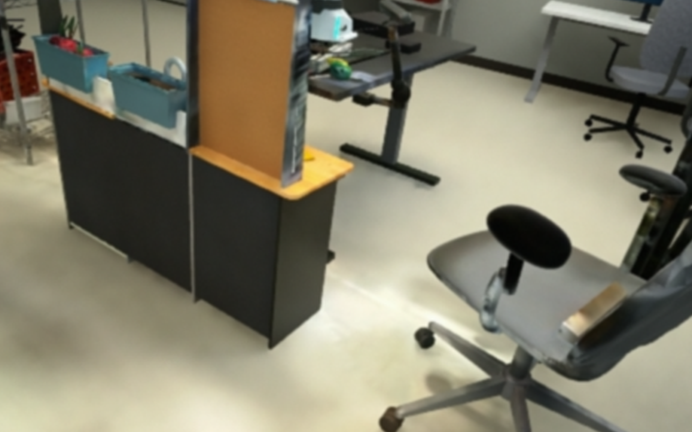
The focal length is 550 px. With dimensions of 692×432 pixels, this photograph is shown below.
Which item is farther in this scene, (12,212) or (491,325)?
(12,212)

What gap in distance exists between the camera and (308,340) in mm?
1813

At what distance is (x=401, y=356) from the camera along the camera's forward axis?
1.80 meters

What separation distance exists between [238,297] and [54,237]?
2.875ft

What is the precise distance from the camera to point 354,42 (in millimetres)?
2341

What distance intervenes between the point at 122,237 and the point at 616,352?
5.345 feet

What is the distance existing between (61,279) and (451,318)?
1.38 meters

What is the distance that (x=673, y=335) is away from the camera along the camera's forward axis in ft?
6.83

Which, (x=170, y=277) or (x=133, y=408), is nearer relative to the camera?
(x=133, y=408)

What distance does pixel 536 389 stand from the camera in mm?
1538

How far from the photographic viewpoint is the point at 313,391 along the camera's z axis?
5.345ft

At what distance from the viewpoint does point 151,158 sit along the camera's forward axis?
1.74 meters

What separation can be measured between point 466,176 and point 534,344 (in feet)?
6.71

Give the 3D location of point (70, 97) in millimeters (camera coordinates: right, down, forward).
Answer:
(-905, -388, 1851)

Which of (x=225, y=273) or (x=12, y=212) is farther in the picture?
(x=12, y=212)

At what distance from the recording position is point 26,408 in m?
1.46

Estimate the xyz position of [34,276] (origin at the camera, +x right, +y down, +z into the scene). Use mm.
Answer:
(-1066, 208, 1920)

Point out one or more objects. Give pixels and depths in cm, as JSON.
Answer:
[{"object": "blue planter box", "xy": [161, 90], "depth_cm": 152.5}]
